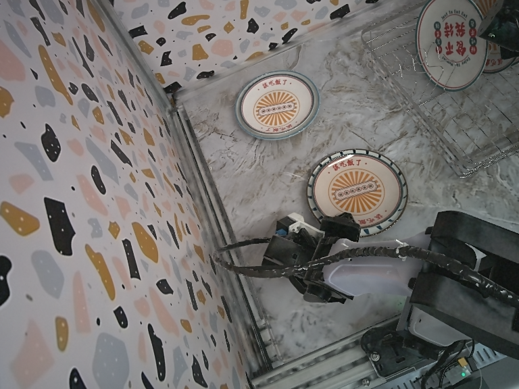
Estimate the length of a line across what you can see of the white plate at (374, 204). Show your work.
True size ≈ 18.1 cm
Edge pixels: (315, 174), (401, 204)
Apparent size = √((401 - 315)² + (204 - 174)²) = 91 px
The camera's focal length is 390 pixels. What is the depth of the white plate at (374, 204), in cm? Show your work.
Depth = focal length × true size / apparent size = 390 × 18.1 / 91 = 77.6 cm
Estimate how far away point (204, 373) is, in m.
0.523
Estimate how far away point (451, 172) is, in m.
0.802
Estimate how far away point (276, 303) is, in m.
0.754
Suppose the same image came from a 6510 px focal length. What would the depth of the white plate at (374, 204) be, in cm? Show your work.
Depth = focal length × true size / apparent size = 6510 × 18.1 / 91 = 1294.8 cm
